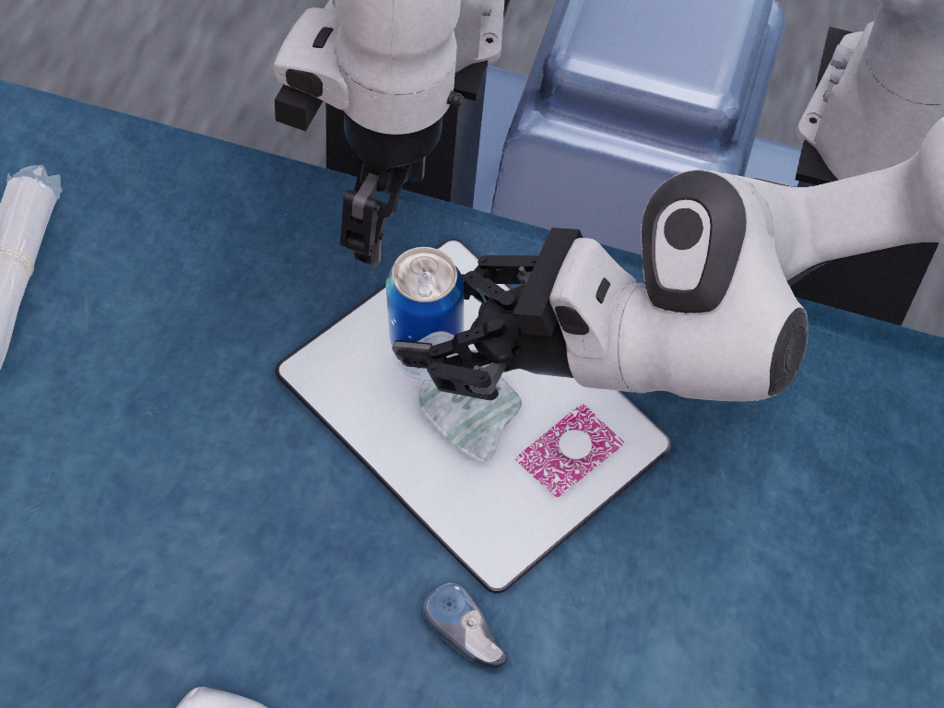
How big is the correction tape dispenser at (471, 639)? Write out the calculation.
Physical size: about 8.4 cm
Opposite edges: (434, 590), (493, 668)
Size in the image = sqrt((493 - 434)^2 + (668 - 590)^2) = 98 px
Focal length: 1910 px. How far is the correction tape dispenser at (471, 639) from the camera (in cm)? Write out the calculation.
Distance from the camera = focal length * physical size / size in the image = 1910 * 8.4 / 98 = 163.7 cm
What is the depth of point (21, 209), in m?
1.770
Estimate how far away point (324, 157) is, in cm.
281.0
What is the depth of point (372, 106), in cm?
138.0
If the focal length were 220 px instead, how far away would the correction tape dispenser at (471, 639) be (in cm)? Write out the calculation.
Distance from the camera = focal length * physical size / size in the image = 220 * 8.4 / 98 = 18.9 cm
